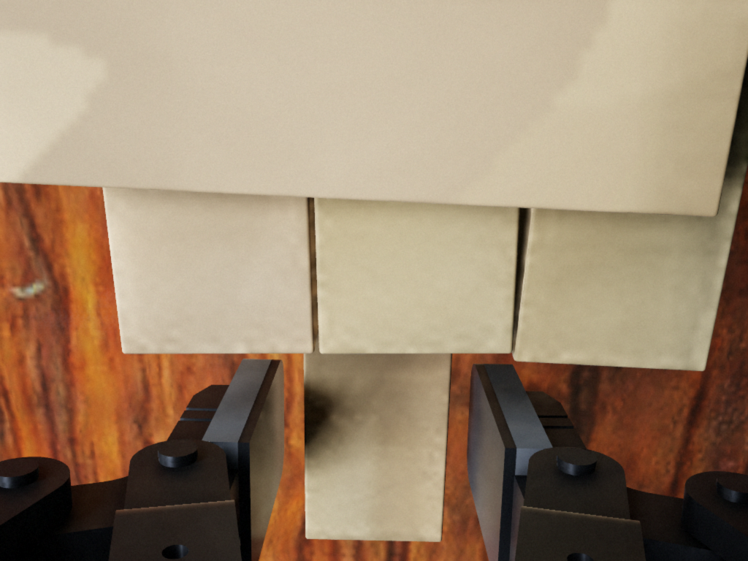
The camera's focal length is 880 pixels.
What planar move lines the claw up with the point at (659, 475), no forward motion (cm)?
7.7 cm right, 4.9 cm down

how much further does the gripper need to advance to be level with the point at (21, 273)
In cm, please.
7.3 cm

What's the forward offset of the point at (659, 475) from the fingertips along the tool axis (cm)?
7.7 cm

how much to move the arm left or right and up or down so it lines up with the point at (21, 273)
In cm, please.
9.0 cm left, 0.9 cm up

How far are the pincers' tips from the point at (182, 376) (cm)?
9.3 cm

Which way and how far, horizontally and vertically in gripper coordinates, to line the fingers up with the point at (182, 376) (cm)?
5.1 cm left, 2.0 cm down

